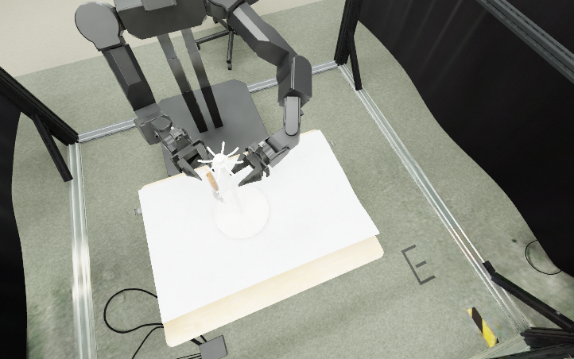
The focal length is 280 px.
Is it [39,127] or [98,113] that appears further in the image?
[98,113]

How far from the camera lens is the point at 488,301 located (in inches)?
61.08

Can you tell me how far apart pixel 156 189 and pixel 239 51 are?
1.605 m

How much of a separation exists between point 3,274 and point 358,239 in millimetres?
1753

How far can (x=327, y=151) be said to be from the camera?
1216 millimetres

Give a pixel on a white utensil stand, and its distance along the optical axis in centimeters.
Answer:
[233, 219], 107.9 centimeters

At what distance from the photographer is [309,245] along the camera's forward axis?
1.054 metres

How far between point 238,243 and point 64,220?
4.308 feet

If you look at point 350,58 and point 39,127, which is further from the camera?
point 350,58

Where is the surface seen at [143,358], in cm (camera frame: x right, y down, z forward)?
(-69.6, 86.0, 142.5)

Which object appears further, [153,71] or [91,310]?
[153,71]

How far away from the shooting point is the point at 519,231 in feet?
5.590

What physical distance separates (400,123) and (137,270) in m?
1.906

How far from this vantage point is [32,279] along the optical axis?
1557mm

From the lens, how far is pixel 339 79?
216.8cm

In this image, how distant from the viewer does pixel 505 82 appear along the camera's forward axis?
4.805 ft

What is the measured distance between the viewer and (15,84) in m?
1.428

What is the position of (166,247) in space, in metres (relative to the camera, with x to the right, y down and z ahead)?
(-0.439, 0.242, 1.044)
